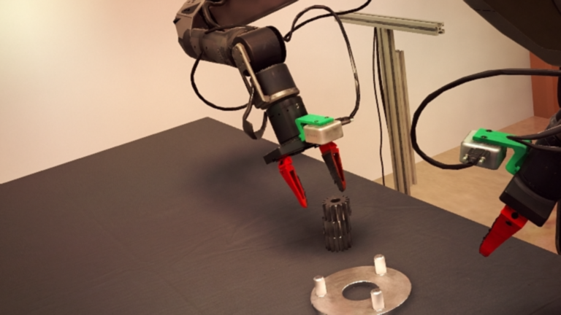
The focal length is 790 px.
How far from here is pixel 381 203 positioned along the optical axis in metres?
1.35

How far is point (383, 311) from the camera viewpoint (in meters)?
1.01

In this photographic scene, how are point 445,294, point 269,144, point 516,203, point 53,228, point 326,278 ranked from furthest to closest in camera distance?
point 269,144 > point 53,228 > point 326,278 > point 445,294 > point 516,203

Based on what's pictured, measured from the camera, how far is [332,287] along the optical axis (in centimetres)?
109.0

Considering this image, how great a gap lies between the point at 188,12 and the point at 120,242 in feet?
1.38

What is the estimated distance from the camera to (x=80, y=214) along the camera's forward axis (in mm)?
1549

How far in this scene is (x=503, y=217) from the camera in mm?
816

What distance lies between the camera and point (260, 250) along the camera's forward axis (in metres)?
1.26

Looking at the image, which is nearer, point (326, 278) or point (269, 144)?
point (326, 278)

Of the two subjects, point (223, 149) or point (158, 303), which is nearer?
point (158, 303)

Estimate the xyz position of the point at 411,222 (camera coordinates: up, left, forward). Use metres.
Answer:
(-0.104, -0.209, 1.255)

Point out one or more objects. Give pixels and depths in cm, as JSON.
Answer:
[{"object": "gear", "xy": [343, 225], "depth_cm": 119.2}, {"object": "silver carrier", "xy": [385, 284], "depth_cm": 107.4}]

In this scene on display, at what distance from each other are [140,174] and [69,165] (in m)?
0.24

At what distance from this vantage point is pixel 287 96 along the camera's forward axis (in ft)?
3.76

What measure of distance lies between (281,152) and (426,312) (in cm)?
29.8

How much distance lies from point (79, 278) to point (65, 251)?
129 mm

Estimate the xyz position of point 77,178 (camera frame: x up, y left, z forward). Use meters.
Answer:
(-0.047, 0.453, 1.760)

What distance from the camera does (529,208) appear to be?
31.09 inches
